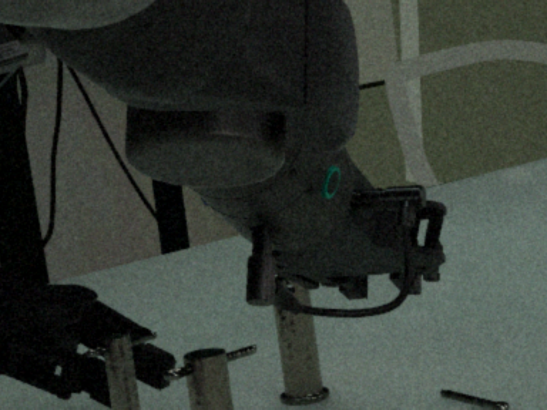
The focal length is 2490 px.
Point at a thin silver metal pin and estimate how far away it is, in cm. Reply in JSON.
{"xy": [123, 385], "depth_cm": 118.7}
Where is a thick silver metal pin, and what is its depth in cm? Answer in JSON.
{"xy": [302, 376], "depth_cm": 126.7}
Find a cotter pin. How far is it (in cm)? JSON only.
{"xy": [472, 399], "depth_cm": 122.4}
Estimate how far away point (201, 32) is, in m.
0.814
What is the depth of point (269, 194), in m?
0.965
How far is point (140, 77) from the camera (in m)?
0.816
